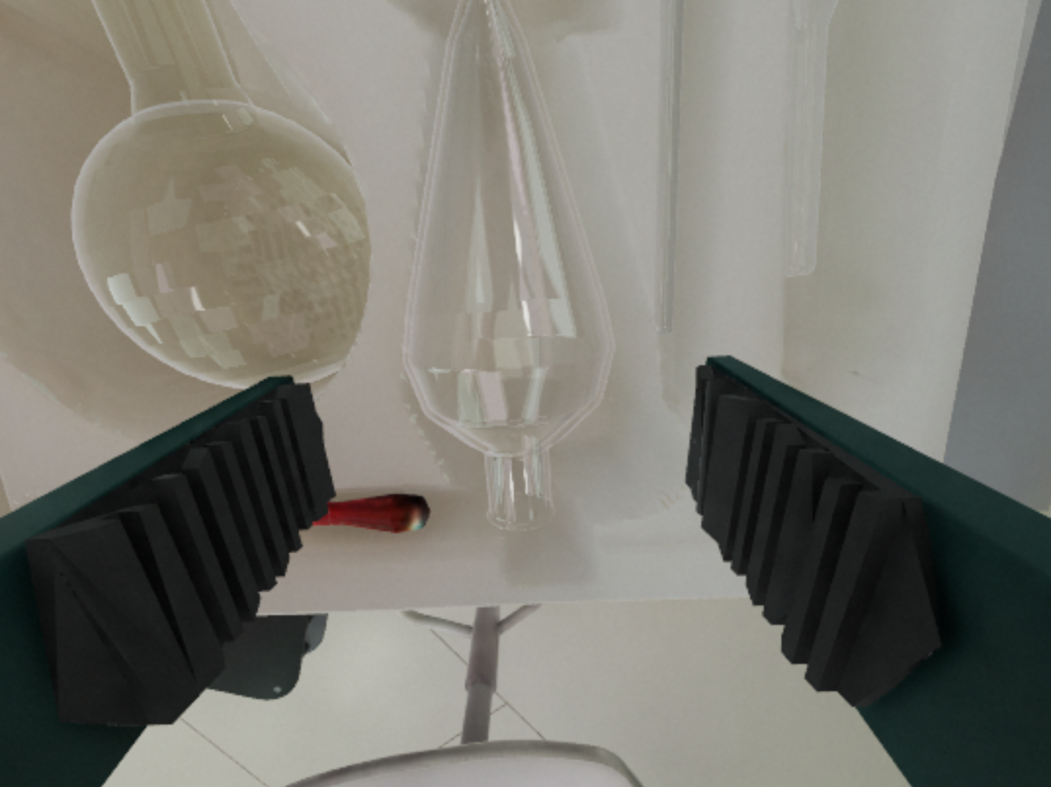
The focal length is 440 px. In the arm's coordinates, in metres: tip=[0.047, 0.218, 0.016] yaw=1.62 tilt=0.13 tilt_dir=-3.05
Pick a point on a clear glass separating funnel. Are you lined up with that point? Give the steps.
Clear glass separating funnel: pixel (516, 284)
Where the gripper would land: (506, 407)
Gap right in the picture ~ 0.003 m
Gap up in the picture ~ 0.026 m
Picture right, in the arm's axes = (cos(yaw), sin(yaw)) = (cos(1.62), sin(1.62)) = (-0.049, 0.999)
Picture up, in the arm's axes = (-sin(yaw), cos(yaw)) = (-0.999, -0.049)
Move = gap right * picture right + gap up * picture up = 0.003 * (-0.049, 0.999) + 0.026 * (-0.999, -0.049) = (-0.026, 0.002) m
Target = tip + move = (0.047, 0.218) + (-0.026, 0.002) = (0.021, 0.220) m
Distance to move = sqrt((-0.026)**2 + 0.002**2) = 0.026 m
Lined up (within 0.02 m)? 0.026 >= 0.02, so no
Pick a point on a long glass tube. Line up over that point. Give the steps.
Long glass tube: pixel (671, 106)
Where the gripper would land: (506, 407)
Gap right in the picture ~ 0.039 m
Gap up in the picture ~ 0.063 m
Picture right, in the arm's axes = (cos(yaw), sin(yaw)) = (cos(1.62), sin(1.62)) = (-0.049, 0.999)
Picture up, in the arm's axes = (-sin(yaw), cos(yaw)) = (-0.999, -0.049)
Move = gap right * picture right + gap up * picture up = 0.039 * (-0.049, 0.999) + 0.063 * (-0.999, -0.049) = (-0.065, 0.036) m
Target = tip + move = (0.047, 0.218) + (-0.065, 0.036) = (-0.018, 0.254) m
Distance to move = sqrt((-0.065)**2 + 0.036**2) = 0.074 m
Lined up before moving (within 0.02 m)? 0.074 >= 0.02, so no
